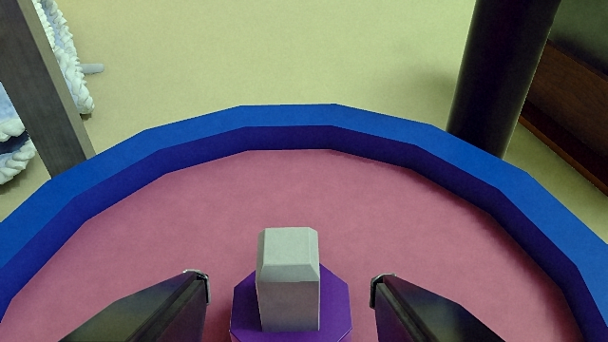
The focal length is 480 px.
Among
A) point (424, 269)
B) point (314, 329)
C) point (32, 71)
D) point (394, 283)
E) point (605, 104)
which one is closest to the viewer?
point (394, 283)

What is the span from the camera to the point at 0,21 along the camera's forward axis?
0.133 m

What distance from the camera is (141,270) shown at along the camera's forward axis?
0.410 ft

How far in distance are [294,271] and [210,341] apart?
42 mm

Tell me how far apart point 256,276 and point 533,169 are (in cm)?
21.5

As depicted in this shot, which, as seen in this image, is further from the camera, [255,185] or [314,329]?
[255,185]

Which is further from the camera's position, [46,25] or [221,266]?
[46,25]

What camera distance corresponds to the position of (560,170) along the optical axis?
25.2cm

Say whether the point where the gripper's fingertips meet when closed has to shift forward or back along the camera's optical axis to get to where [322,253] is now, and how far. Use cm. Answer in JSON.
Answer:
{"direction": "forward", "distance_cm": 5.6}

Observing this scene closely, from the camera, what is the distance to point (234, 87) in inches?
12.30

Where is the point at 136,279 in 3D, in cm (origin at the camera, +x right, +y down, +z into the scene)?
(-4.3, 2.8, 12.3)

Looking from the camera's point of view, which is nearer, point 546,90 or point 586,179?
point 586,179

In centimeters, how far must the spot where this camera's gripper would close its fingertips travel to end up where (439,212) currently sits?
7.7

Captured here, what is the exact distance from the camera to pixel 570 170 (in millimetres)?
252

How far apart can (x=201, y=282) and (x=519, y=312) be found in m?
0.083

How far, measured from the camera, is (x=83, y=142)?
0.559 ft

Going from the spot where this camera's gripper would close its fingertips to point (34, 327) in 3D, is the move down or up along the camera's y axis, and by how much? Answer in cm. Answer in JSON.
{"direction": "down", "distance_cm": 2.0}

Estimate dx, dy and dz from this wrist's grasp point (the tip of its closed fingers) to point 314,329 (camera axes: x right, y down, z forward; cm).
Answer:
(0.3, 1.3, 2.1)

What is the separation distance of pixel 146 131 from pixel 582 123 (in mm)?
225

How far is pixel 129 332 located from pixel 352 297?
0.081 m

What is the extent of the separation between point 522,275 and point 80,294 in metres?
0.111

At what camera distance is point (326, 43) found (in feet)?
1.159

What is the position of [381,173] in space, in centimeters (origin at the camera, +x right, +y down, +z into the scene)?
(2.4, 0.1, 15.0)

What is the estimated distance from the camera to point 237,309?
0.317 feet

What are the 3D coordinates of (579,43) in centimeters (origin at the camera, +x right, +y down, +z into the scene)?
(14.6, -6.8, 25.6)

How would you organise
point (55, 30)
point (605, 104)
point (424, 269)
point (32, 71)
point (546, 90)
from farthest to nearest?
point (55, 30) → point (546, 90) → point (605, 104) → point (32, 71) → point (424, 269)

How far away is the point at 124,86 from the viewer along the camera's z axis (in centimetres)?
31.5
